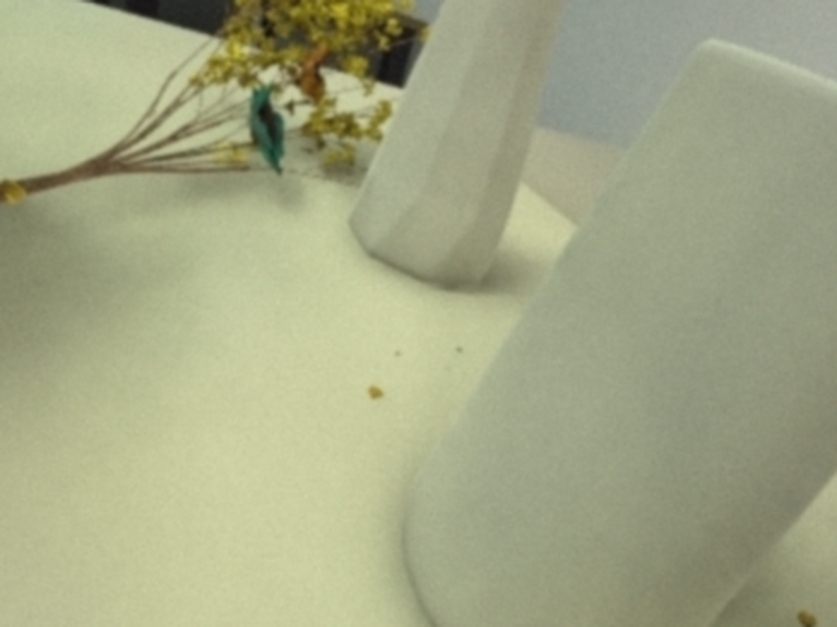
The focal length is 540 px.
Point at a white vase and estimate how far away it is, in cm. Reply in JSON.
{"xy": [467, 176], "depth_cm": 23.1}
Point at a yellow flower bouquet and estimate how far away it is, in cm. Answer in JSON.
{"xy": [272, 135], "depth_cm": 25.8}
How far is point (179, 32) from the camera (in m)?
0.438
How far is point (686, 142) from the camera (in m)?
0.081
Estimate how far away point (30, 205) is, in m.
0.194
